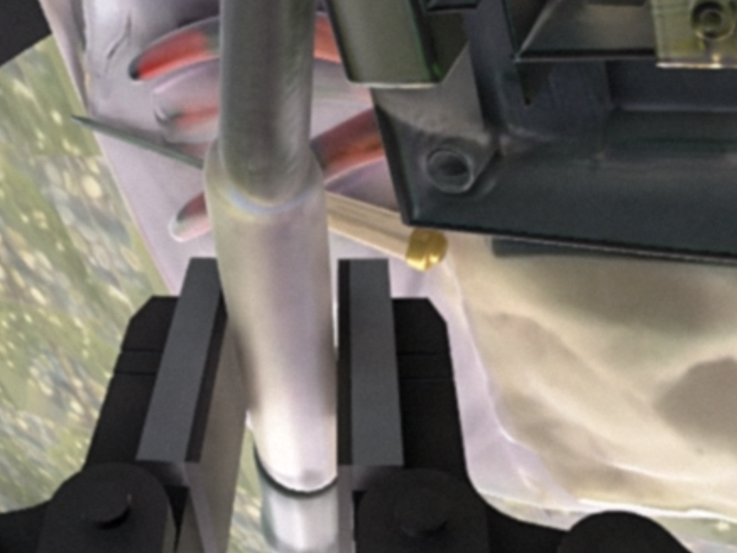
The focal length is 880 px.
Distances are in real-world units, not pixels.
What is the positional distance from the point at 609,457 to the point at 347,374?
19.0 centimetres

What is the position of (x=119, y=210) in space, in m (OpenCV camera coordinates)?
(-0.388, -0.099, 1.323)

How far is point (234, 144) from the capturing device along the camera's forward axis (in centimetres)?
7.6

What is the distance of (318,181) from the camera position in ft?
0.27

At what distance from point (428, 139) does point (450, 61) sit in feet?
0.07

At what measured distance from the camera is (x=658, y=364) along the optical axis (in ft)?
0.71

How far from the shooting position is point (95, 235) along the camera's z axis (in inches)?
54.97

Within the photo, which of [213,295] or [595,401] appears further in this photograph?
[595,401]

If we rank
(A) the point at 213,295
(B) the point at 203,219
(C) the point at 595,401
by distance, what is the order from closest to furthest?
(A) the point at 213,295
(C) the point at 595,401
(B) the point at 203,219

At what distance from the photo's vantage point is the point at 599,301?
0.22 metres

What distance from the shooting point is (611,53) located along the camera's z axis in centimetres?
14.3

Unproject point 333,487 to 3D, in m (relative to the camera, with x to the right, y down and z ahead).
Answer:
(-0.005, 0.034, 0.137)

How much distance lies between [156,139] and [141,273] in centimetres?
115.4

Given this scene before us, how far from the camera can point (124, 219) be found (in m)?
1.33

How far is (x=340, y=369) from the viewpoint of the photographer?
97 mm

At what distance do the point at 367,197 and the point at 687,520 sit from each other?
1128mm
